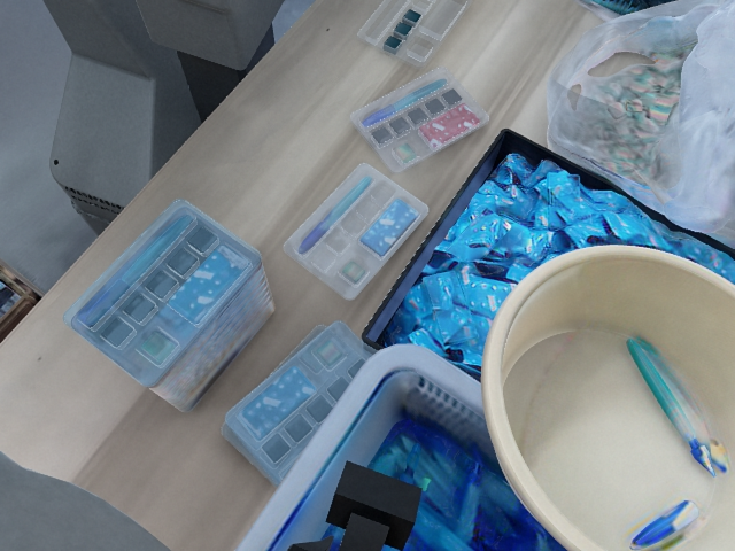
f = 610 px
Which of the clear compartment tray at (325,242) and the spot at pixel (463,285) is the camera farther from?
Answer: the clear compartment tray at (325,242)
How far back from the lens is the blue sachet at (433,290) in inches?
Answer: approximately 23.5 in
Determine whether the spot at pixel (214,10) is located at a distance greater than 10 in from the camera. Yes or no?
Answer: yes
The spot at pixel (218,321) or the spot at pixel (86,220), farther from camera?
Answer: the spot at pixel (86,220)
Please estimate how far the blue sachet at (433,290) lies from the clear compartment tray at (325,242). (Unit: inches)
Answer: approximately 6.5 in
What's the spatial distance between the spot at pixel (463,318) and the spot at pixel (218,321) in inches?
Answer: approximately 9.0 in
Where along the depth axis is the spot at pixel (178,5), counting from the camera in inches?
Answer: approximately 32.5 in
